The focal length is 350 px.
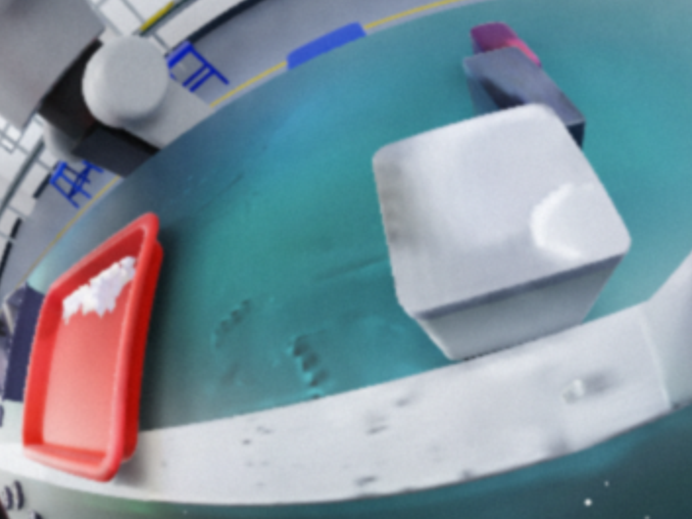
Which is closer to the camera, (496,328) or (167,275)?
(496,328)

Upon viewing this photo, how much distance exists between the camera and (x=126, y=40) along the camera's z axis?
37.4 centimetres

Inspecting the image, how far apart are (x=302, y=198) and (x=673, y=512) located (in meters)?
0.302

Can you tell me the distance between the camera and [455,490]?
0.133m

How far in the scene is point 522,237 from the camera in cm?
9.4

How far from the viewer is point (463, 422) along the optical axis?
0.461 ft

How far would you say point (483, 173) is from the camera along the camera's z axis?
0.110 meters

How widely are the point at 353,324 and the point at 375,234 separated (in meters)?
0.058

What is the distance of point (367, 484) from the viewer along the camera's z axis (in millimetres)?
145

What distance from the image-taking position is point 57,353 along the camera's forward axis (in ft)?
1.179

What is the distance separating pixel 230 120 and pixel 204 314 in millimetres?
244

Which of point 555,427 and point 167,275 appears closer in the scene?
point 555,427

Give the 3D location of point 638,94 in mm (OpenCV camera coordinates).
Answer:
(214, -136, 183)

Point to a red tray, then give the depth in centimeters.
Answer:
(104, 396), 26.3 centimeters

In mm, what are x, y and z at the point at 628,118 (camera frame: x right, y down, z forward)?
(192, -108, 179)

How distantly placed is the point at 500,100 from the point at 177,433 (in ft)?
0.933

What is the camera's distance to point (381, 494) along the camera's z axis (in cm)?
14.0

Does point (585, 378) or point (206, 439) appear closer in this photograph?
point (585, 378)
